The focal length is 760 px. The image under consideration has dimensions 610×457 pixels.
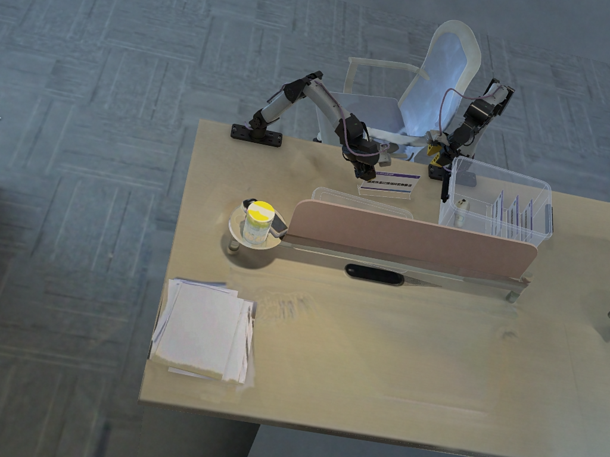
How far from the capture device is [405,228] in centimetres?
244.9

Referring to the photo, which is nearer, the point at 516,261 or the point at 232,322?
the point at 232,322

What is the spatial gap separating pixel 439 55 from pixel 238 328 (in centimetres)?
176.4

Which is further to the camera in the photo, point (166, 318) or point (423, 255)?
point (423, 255)

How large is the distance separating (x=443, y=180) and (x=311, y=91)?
63.6 cm

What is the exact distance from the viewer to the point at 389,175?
272.3 cm

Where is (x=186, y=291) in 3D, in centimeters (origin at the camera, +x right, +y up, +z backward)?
(-37.4, -20.1, -240.1)

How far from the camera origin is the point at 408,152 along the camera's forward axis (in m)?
3.543

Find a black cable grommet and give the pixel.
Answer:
(394,278)

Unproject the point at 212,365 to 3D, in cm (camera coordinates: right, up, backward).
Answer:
(-27.6, -40.8, -225.8)

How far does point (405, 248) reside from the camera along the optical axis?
99.53 inches

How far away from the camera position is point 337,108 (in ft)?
8.335

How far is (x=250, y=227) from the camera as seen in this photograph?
236.2 centimetres

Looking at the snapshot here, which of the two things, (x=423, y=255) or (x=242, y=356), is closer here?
(x=242, y=356)

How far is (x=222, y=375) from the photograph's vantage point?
2246 mm

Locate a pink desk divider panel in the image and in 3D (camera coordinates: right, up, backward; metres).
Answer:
(438, 237), at (0.434, -0.030, -2.473)

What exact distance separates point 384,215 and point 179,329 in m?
0.732

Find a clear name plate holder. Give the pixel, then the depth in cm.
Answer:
(495, 209), 293.8 cm

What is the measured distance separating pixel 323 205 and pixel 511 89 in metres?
0.874

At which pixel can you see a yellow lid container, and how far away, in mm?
[252,230], 2369 mm

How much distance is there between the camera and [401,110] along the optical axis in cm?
372.9
